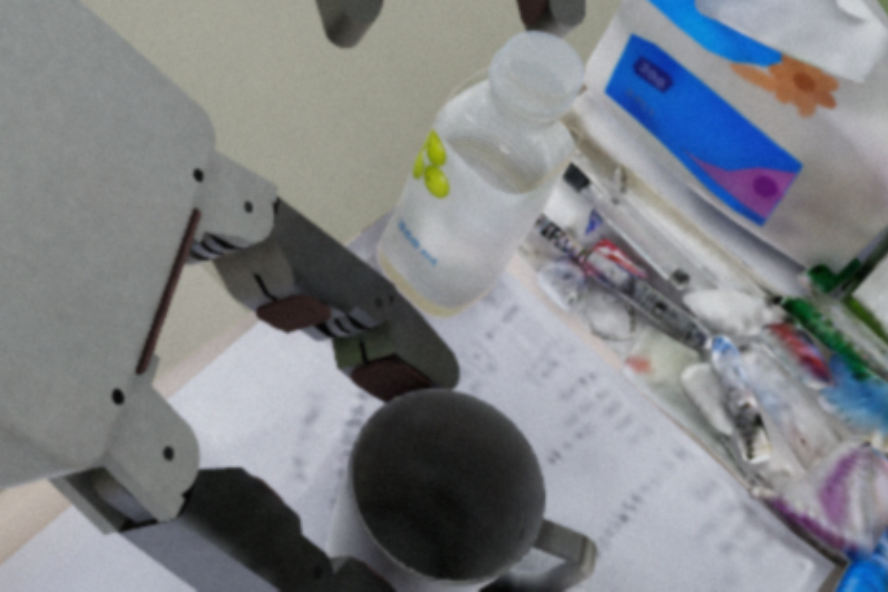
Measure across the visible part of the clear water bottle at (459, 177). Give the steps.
Physical size: about 6.9 cm
Endpoints: (419, 152), (533, 224)
Apparent size = sqrt((533 - 419)^2 + (224 - 152)^2) = 135 px
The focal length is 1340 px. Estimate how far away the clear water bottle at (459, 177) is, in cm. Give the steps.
Distance = focal length * physical size / apparent size = 1340 * 6.9 / 135 = 68.5 cm
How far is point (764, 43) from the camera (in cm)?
72.1
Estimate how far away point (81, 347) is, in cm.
43.6
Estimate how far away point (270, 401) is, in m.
0.66
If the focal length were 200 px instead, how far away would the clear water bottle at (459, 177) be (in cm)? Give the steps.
Distance = focal length * physical size / apparent size = 200 * 6.9 / 135 = 10.2 cm
